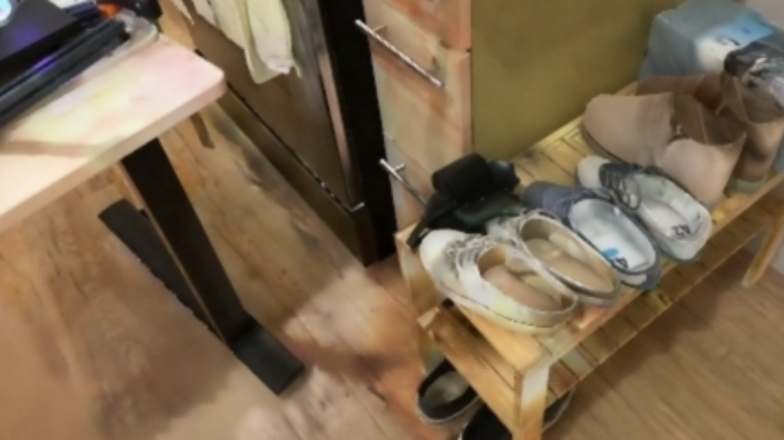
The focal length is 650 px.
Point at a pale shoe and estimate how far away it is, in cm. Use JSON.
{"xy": [493, 296], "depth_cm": 81.3}
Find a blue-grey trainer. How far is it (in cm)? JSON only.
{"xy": [602, 216], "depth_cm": 90.9}
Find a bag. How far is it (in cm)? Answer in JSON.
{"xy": [745, 33], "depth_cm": 93.6}
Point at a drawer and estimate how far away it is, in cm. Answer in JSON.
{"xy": [415, 104], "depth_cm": 100.1}
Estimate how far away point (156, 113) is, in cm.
71.8
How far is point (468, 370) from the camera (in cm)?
104.2
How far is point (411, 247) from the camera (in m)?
0.89
